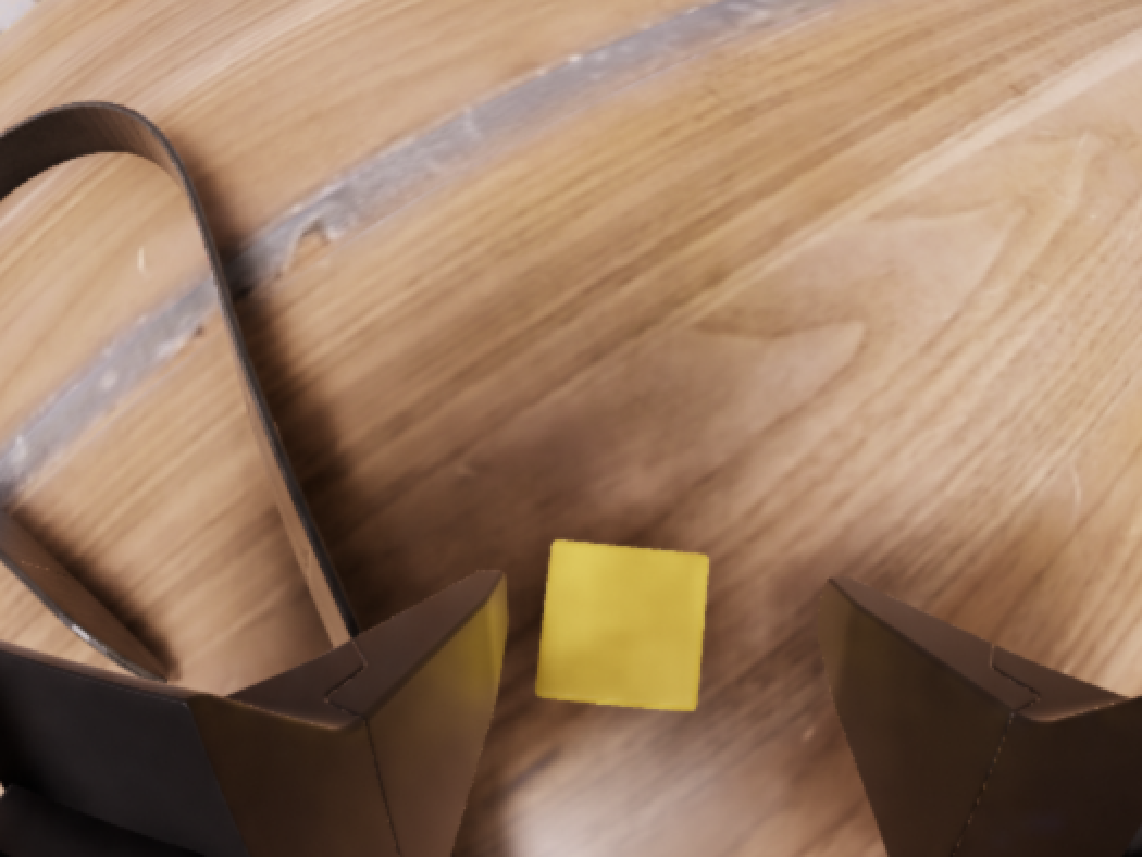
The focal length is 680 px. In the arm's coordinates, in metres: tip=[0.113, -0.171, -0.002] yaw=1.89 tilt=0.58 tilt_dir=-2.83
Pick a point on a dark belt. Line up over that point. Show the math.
Dark belt: pixel (96, 120)
Going straight down, the gripper lands at: (656, 614)
Error right in the picture ≈ -0.172 m
Error up in the picture ≈ 0.129 m
Picture right, in the arm's axes = (cos(yaw), sin(yaw)) = (cos(1.89), sin(1.89)) = (-0.314, 0.949)
Picture up, in the arm's axes = (-sin(yaw), cos(yaw)) = (-0.949, -0.314)
Move = error right · picture right + error up · picture up = -0.172 · (-0.314, 0.949) + 0.129 · (-0.949, -0.314) = (-0.068, -0.204) m
Goal = tip + move = (0.113, -0.171) + (-0.068, -0.204) = (0.045, -0.375) m
Length of the move = √((-0.068)² + (-0.204)²) = 0.215 m
Lined up before the move (within 0.02 m)? 0.215 ≥ 0.02, so no
